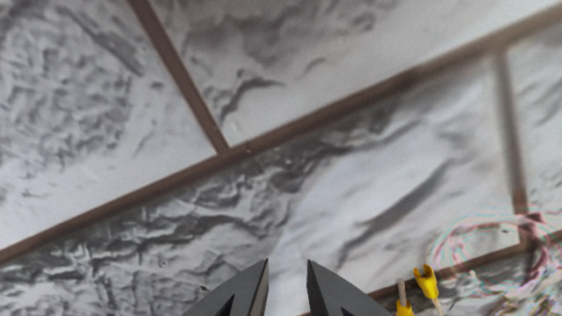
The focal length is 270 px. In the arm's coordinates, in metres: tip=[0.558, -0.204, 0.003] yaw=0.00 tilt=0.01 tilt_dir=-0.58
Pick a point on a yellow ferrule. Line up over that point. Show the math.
Yellow ferrule: at (429, 285)
Where the gripper would land: (284, 222)
Offset right in the image ≈ 0.063 m
Offset up in the image ≈ -0.028 m
Image right, in the arm's axes = (cos(yaw), sin(yaw)) = (cos(0.00), sin(0.00)) = (1.000, 0.000)
Image up, in the arm's axes = (-sin(yaw), cos(yaw)) = (0.000, 1.000)
Move = offset right × image right + offset up × image up = 0.063 × (1.000, 0.000) + (-0.028) × (0.000, 1.000) = (0.063, -0.028) m
Target = tip + move = (0.558, -0.204) + (0.063, -0.028) = (0.621, -0.232) m
Length of the move = √(0.063² + (-0.028)²) = 0.069 m
Already lined up (within 0.02 m)? 0.069 ≥ 0.02, so no
